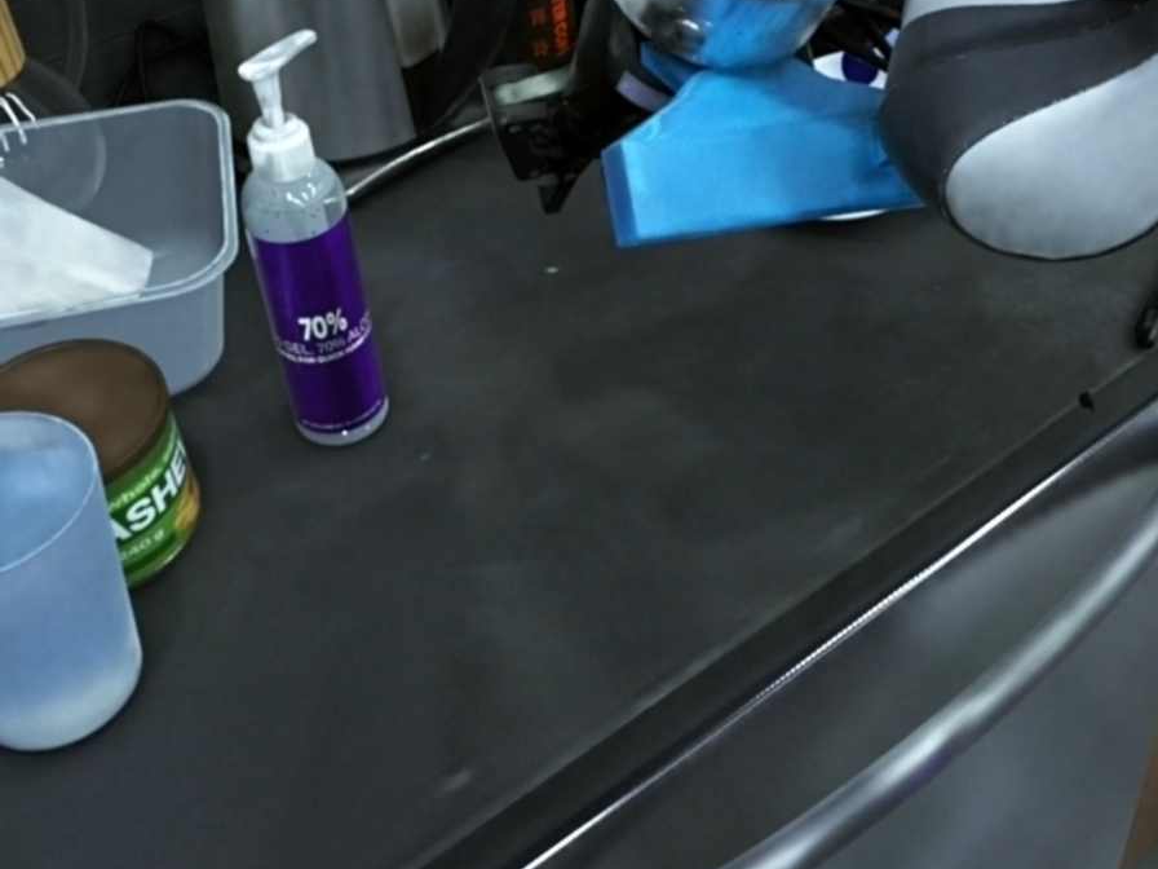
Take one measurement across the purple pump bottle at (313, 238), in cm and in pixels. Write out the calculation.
Actual size ≈ 4.7 cm
Opposite edges: (250, 251), (352, 231)
Size in pixels = √((352 − 250)² + (251 − 231)²) = 104 px
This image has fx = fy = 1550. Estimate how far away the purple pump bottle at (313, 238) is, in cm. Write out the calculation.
Depth = focal length × actual size / size in pixels = 1550 × 4.7 / 104 = 70.0 cm
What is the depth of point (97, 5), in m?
1.011
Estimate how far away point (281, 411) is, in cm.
80.1
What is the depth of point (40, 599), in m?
0.587
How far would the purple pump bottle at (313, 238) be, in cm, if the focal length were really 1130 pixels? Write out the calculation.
Depth = focal length × actual size / size in pixels = 1130 × 4.7 / 104 = 51.1 cm
